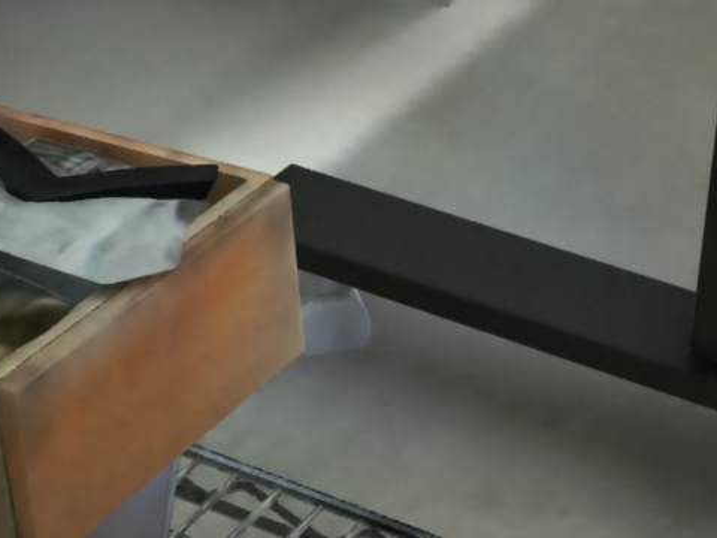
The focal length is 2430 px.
[request] Find the depth of point column 300, row 172. In inches, please. Leave out the unit.
[reply] 52.6
[request] Tell me which of point column 2, row 363 and point column 375, row 286 sits nearer to the lens.
[reply] point column 2, row 363
[request] Is point column 85, row 462 less than 10in from the camera? Write 1 for yes and 0 for no.
[reply] 0
[request] depth of point column 516, row 308
In inches, please. Leave out the unit.
[reply] 48.1
[request] Tell me the distance from the camera to point column 85, row 404. In inches, please. Leave out the unit.
[reply] 26.4
[request] What depth would a depth sensor at the camera report for point column 181, row 206, in inches? Leave out the unit.
[reply] 28.2
